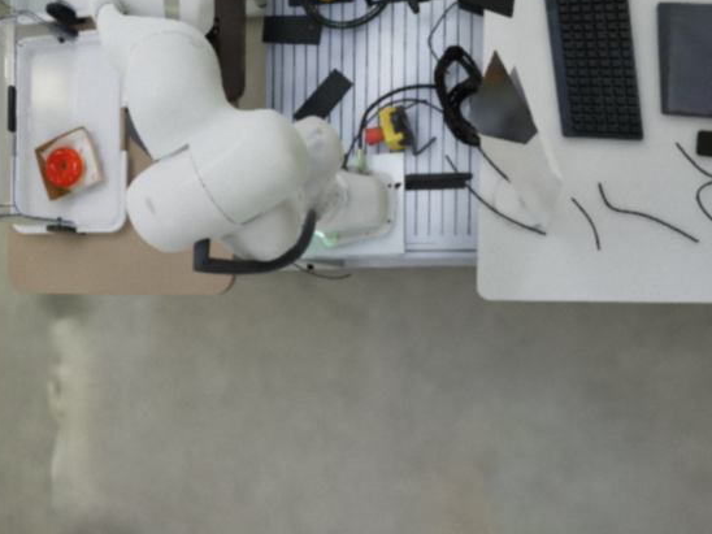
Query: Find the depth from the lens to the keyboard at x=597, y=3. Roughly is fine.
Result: 117cm
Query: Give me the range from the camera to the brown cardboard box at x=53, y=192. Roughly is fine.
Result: 135cm
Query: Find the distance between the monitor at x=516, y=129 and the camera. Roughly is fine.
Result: 80cm
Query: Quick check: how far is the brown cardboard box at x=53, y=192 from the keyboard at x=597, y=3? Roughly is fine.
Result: 125cm
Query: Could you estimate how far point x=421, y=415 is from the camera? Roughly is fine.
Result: 203cm
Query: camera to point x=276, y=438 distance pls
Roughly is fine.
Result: 216cm
